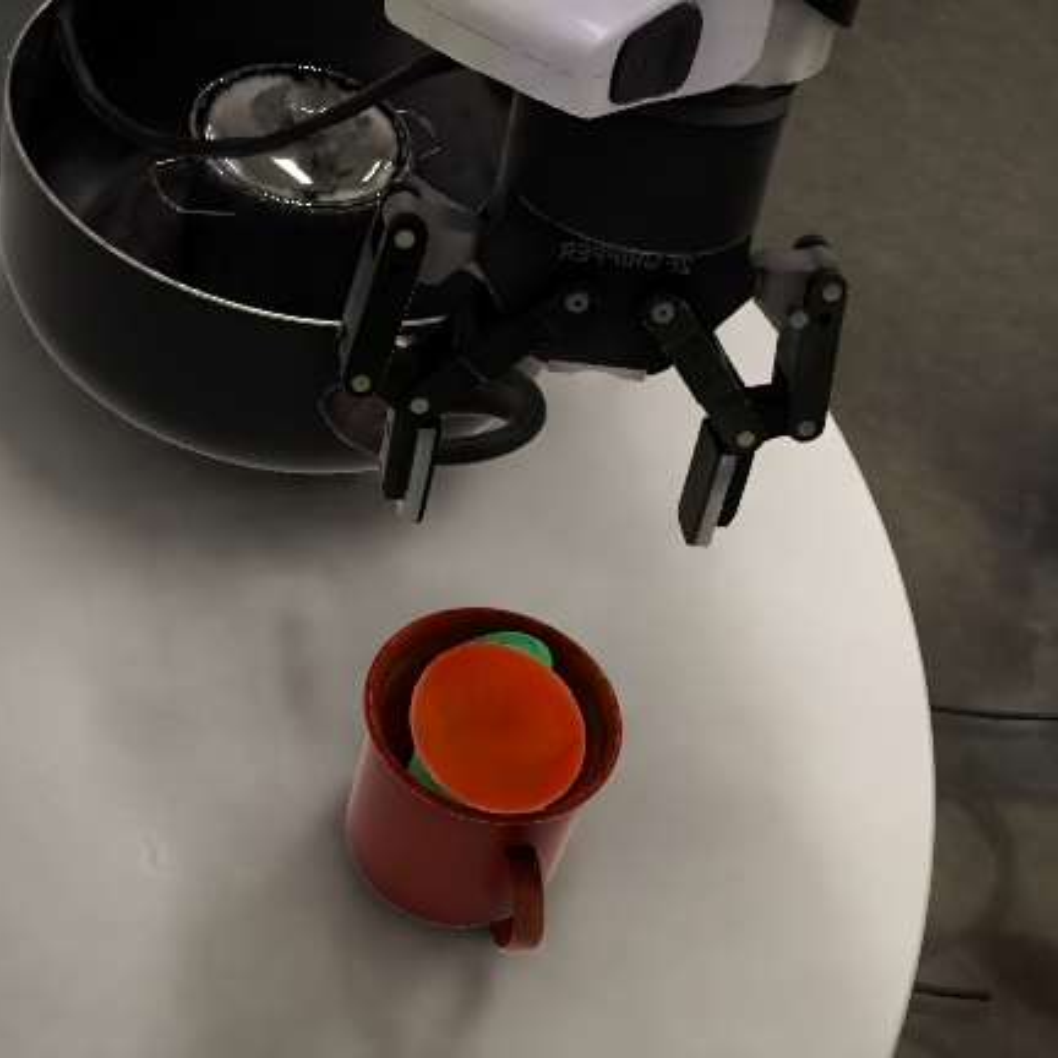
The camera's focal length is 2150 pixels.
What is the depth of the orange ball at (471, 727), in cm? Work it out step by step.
Actual size: about 5.6 cm
Opposite edges: (411, 727), (582, 727)
Apparent size = 582 - 411 = 171 px
Distance from the camera = focal length * actual size / apparent size = 2150 * 5.6 / 171 = 70.4 cm
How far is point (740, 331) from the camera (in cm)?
104.4
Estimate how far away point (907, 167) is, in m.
2.480
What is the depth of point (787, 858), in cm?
84.4
